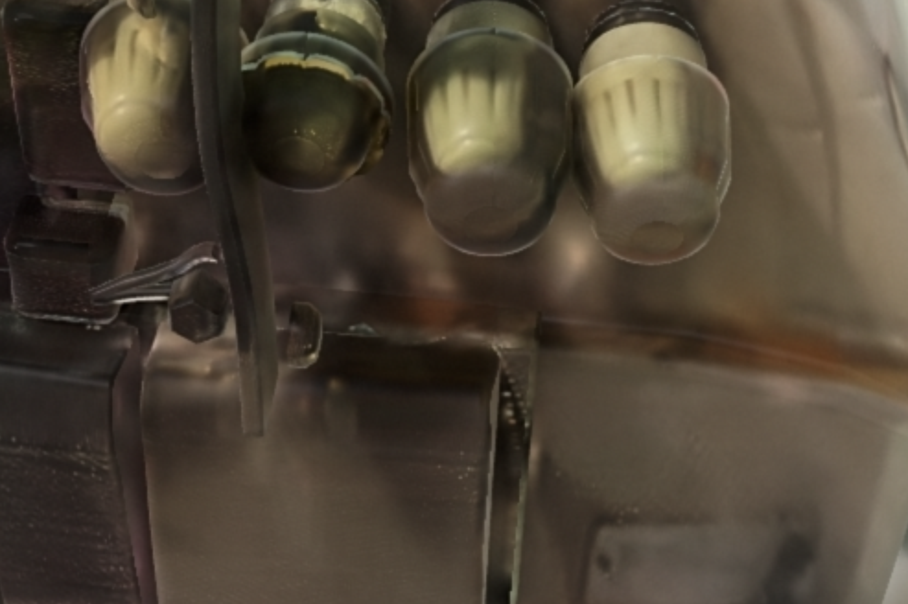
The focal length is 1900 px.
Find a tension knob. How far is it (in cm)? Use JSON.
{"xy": [312, 129], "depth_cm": 33.3}
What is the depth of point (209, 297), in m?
0.348
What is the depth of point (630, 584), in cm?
45.7
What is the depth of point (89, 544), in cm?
41.1
